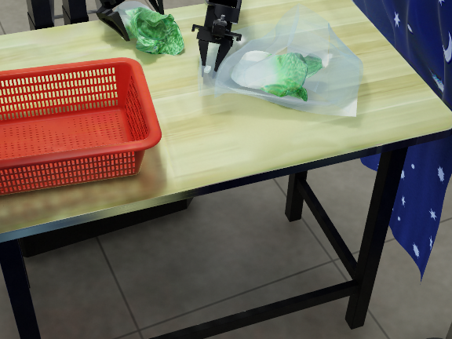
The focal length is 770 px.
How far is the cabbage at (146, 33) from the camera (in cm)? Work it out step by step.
Real size ≈ 9.6 cm
Endpoints: (140, 50), (156, 11)
Size in pixels = sqrt((156 - 140)^2 + (50 - 11)^2) = 42 px
Distance = focal length * real size / size in pixels = 770 * 9.6 / 42 = 176.0 cm
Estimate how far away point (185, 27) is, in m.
1.768
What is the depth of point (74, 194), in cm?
135.8
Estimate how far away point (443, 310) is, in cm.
214.2
